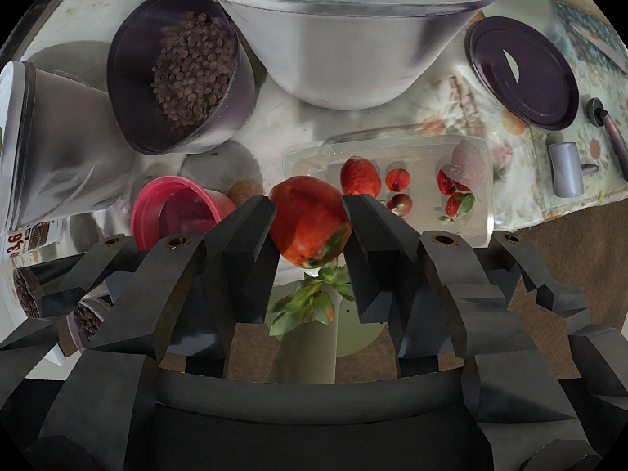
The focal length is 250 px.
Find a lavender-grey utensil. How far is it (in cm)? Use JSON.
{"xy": [566, 160], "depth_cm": 16.3}
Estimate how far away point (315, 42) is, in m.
0.099
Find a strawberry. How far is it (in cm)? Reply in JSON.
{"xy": [307, 236], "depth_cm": 9.1}
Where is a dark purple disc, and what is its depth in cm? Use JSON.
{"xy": [539, 65], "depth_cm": 16.7}
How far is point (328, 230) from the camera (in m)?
0.093
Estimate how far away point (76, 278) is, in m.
0.032
